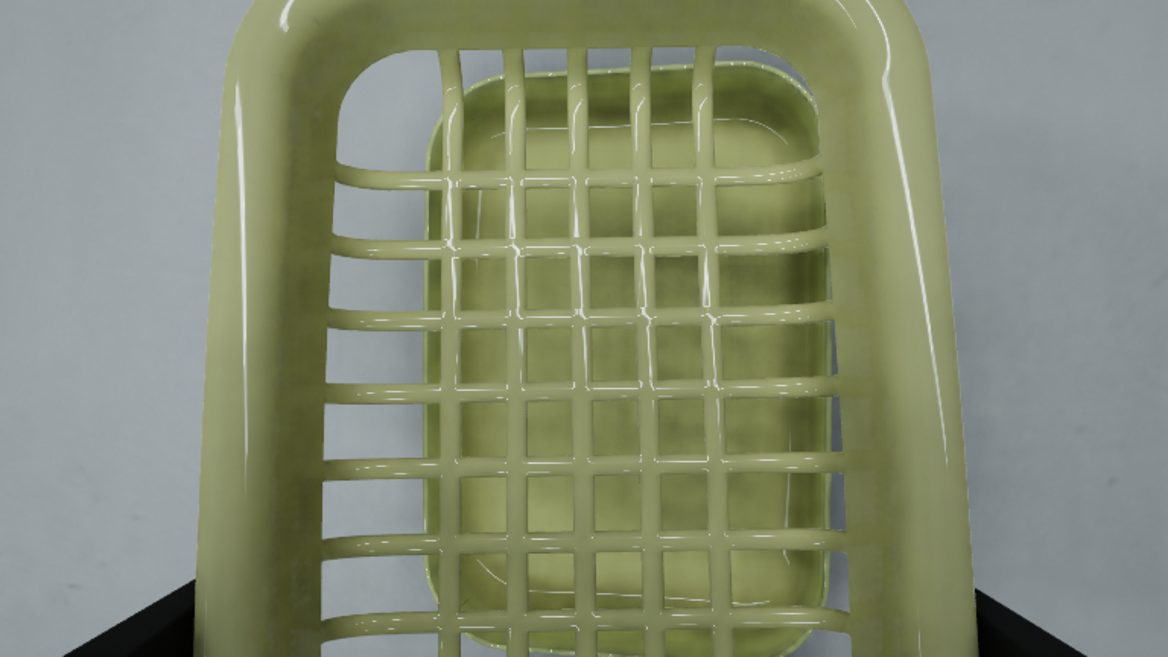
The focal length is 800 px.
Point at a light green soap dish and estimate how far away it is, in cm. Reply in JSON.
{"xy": [887, 552], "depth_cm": 9.2}
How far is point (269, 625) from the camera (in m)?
0.089
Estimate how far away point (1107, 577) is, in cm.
16.5
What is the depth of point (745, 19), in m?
0.104
